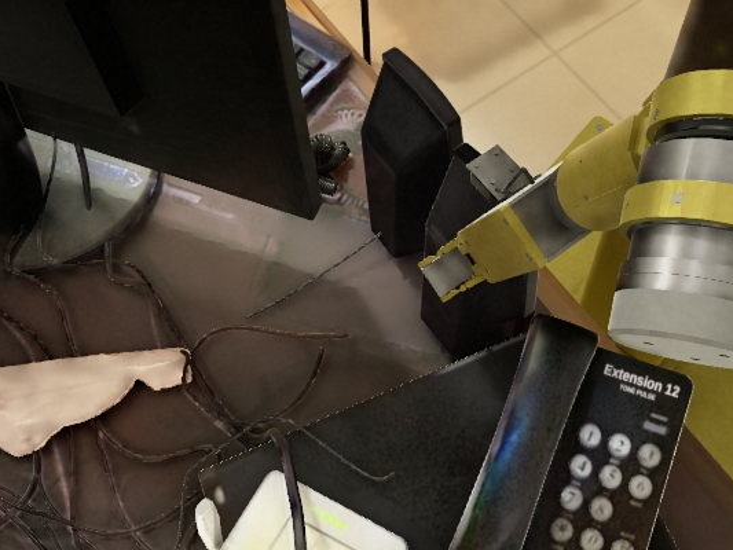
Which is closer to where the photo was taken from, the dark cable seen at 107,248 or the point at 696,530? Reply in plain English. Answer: Depth-wise, of the dark cable seen at 107,248 and the point at 696,530, the nearer is the point at 696,530.
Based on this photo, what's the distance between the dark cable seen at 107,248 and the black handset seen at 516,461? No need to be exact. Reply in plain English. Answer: The 3D distance between the dark cable seen at 107,248 and the black handset seen at 516,461 comes to 0.48 meters.
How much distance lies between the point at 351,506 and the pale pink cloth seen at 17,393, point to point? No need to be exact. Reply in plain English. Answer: A string stretched from the point at 351,506 to the pale pink cloth seen at 17,393 would measure 0.34 meters.
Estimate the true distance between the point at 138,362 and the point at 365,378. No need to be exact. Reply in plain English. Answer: The estimated distance from the point at 365,378 to the point at 138,362 is 0.21 meters.
